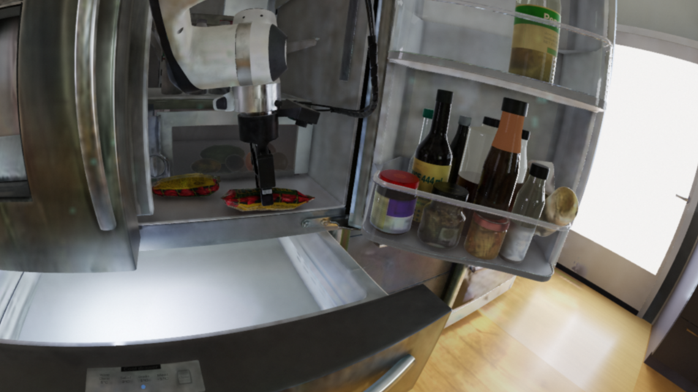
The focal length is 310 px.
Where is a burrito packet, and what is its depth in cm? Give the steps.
Location: (290, 201)
Edges: (222, 200), (314, 197)
Apparent size = sqrt((314 - 222)**2 + (200 - 197)**2) = 92 px
True size ~ 18.1 cm
Distance from the camera = focal length * true size / apparent size = 310 * 18.1 / 92 = 61.0 cm
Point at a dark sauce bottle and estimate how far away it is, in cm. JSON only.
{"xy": [508, 141], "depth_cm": 37.7}
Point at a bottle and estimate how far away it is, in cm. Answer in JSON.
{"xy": [532, 196], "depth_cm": 38.1}
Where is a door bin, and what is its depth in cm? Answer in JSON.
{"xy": [429, 227], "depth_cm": 43.3}
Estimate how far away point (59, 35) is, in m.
0.241
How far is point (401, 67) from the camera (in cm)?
51.9
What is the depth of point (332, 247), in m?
0.657
